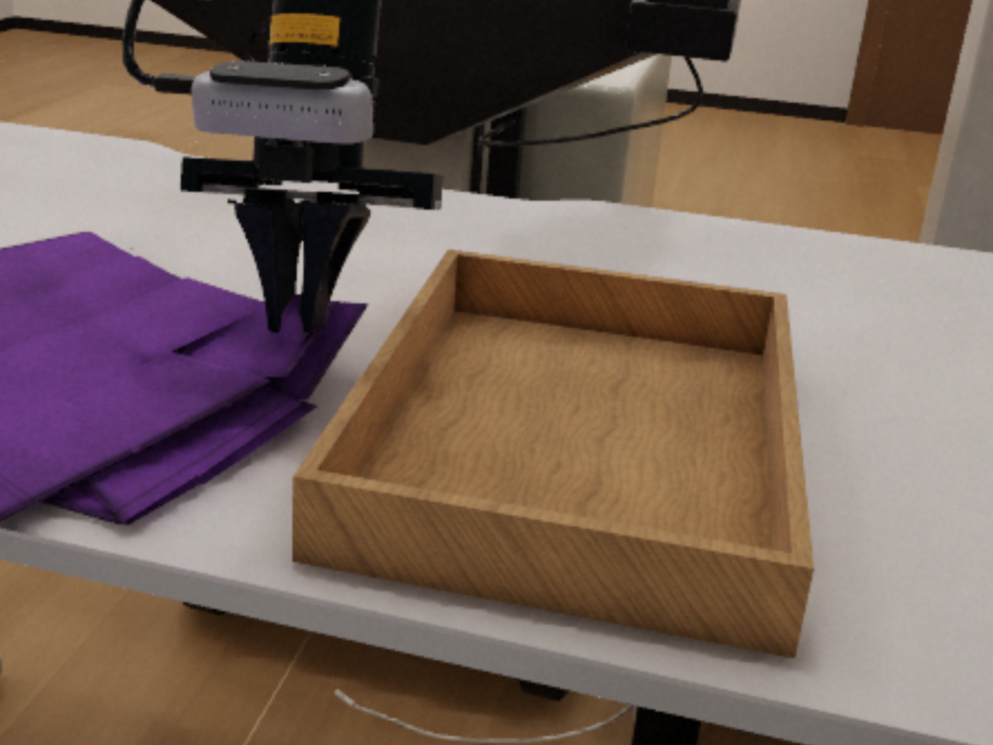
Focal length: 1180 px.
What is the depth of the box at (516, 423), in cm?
53.8
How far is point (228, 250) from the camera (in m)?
0.86
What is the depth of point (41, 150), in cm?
106.5
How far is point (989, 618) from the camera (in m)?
0.50
